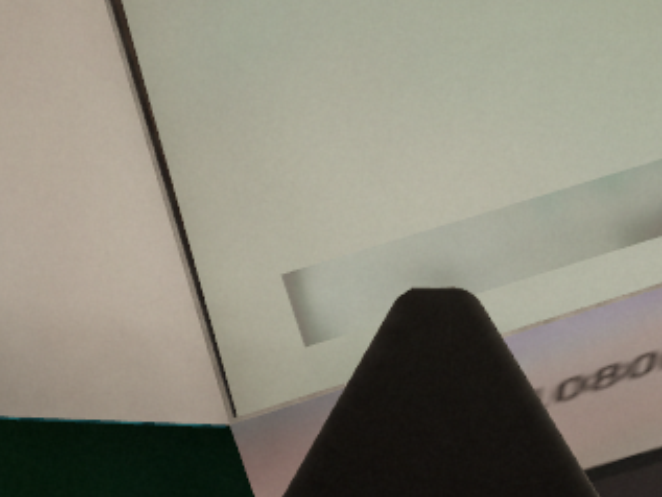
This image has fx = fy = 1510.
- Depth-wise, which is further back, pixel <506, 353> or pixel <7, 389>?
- Pixel <7, 389>
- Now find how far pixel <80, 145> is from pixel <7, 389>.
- 1.4 in
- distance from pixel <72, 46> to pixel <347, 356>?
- 2.0 in
